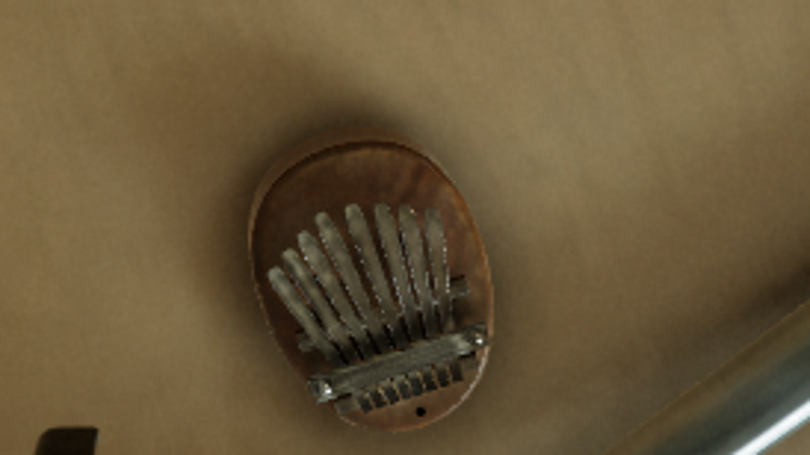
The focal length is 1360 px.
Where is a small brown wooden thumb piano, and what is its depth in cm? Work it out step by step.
Location: (391, 358)
Endpoints: (324, 133), (422, 426)
Span in pixels = sqrt((422 - 324)**2 + (426 - 133)**2) = 309 px
Actual span ~ 7.1 cm
Distance from the camera = focal length * actual span / span in pixels = 1360 * 7.1 / 309 = 31.2 cm
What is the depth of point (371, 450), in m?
0.328
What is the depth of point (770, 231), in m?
0.319
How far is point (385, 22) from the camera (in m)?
0.304
